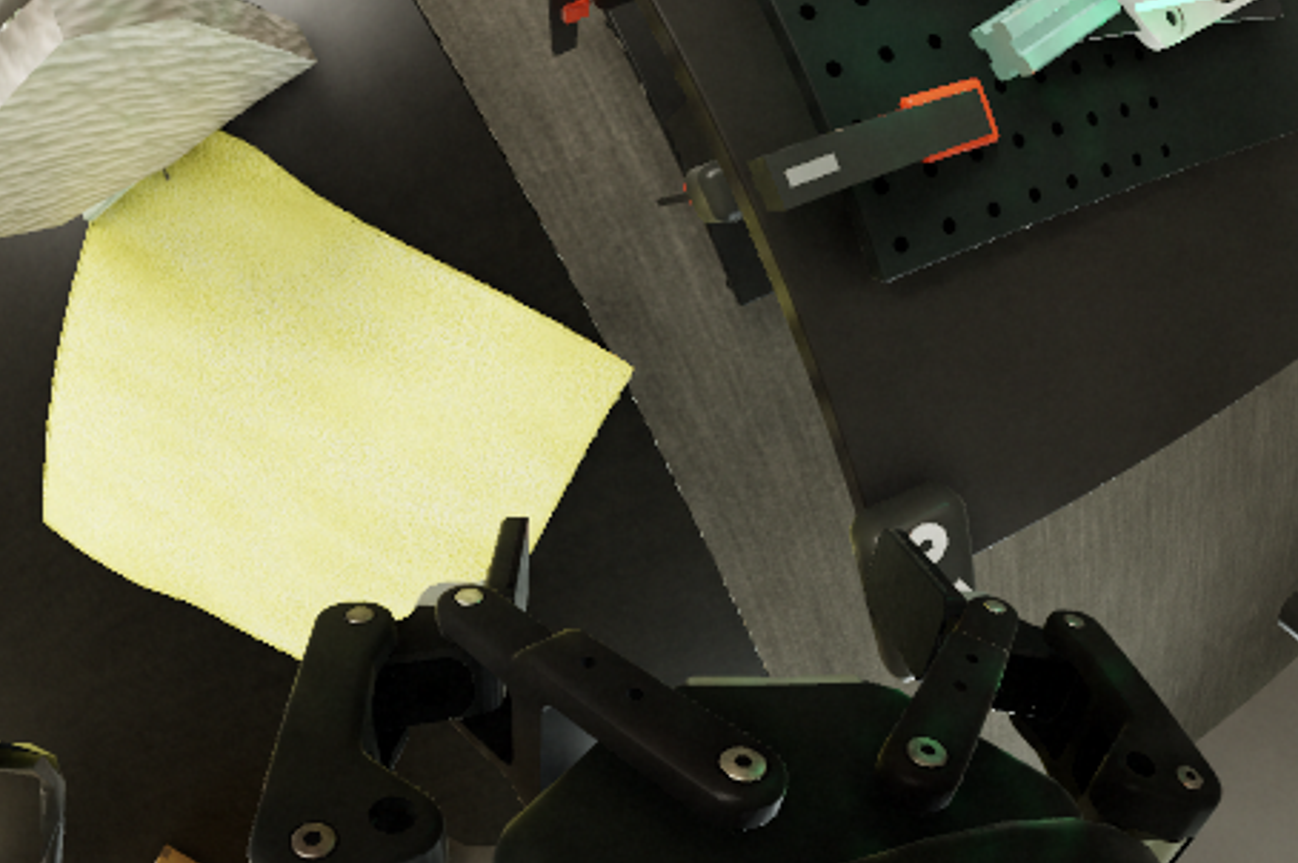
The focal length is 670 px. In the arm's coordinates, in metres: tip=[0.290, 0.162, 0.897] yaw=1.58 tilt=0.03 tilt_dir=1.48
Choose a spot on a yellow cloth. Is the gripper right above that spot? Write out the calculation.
Yellow cloth: at (221, 432)
Where the gripper would land: (585, 270)
Offset right in the image ≈ -0.261 m
Offset up in the image ≈ -0.054 m
Image right, in the arm's axes = (cos(yaw), sin(yaw)) = (cos(1.58), sin(1.58)) = (-0.009, 1.000)
Image up, in the arm's axes = (-sin(yaw), cos(yaw)) = (-1.000, -0.009)
Move = offset right × image right + offset up × image up = -0.261 × (-0.009, 1.000) + (-0.054) × (-1.000, -0.009) = (0.056, -0.261) m
New position = tip + move = (0.290, 0.162) + (0.056, -0.261) = (0.346, -0.099) m
Distance to move = √(0.056² + (-0.261)²) = 0.267 m
Lined up (within 0.02 m)? 0.267 ≥ 0.02, so no
